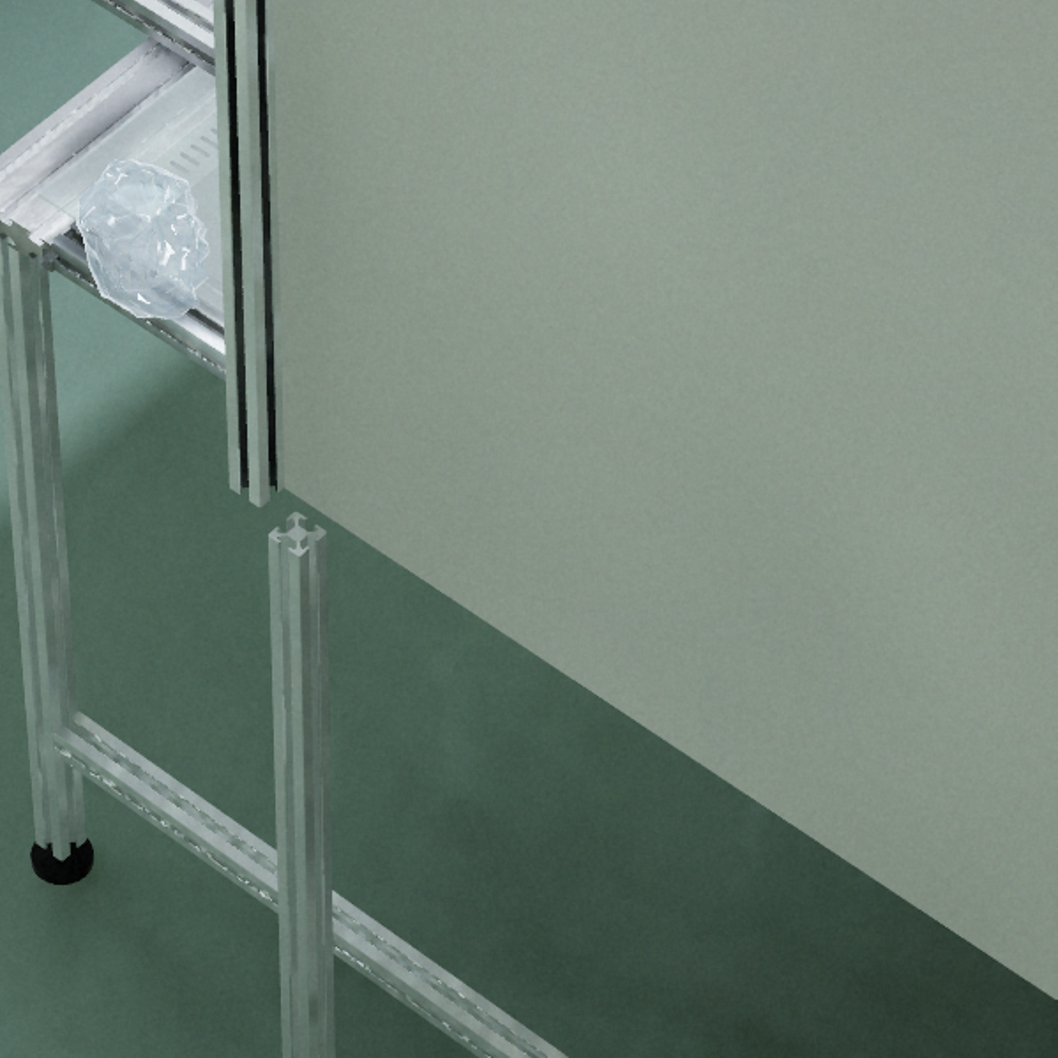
> Does the clear plastic bag near (135, 205) fit in 0.1 feet of space side to side? Return JSON.
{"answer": false}
